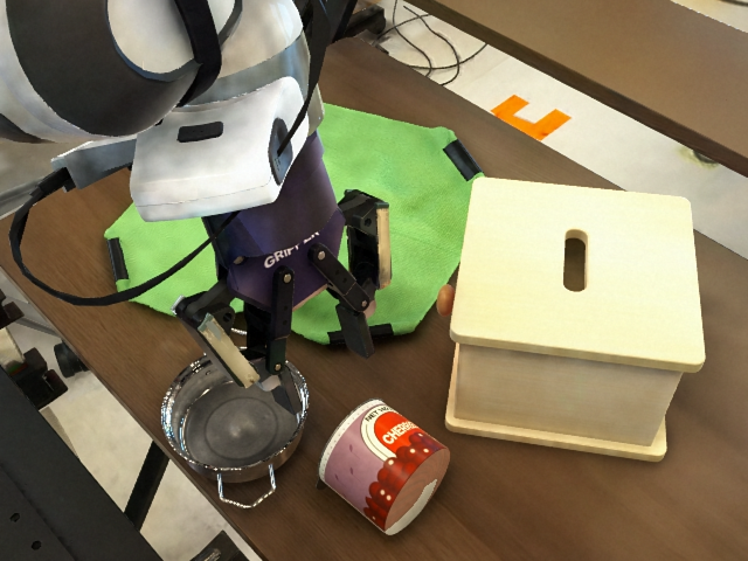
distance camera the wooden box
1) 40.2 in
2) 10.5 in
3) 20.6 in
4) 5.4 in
3) 20.6 in

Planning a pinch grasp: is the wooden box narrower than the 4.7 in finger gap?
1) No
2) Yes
1) No

